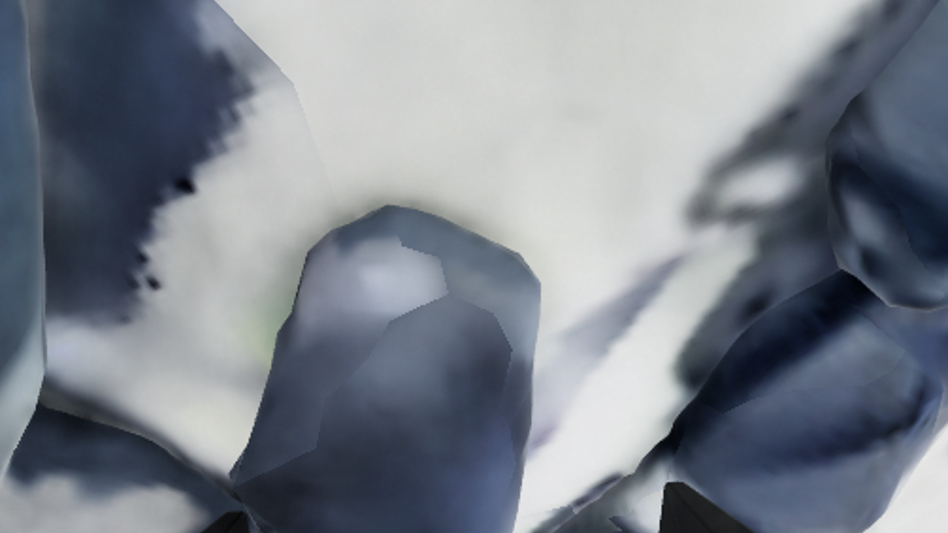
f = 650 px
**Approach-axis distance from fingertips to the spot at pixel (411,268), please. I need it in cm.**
0.9cm.

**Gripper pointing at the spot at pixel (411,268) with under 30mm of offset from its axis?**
No.

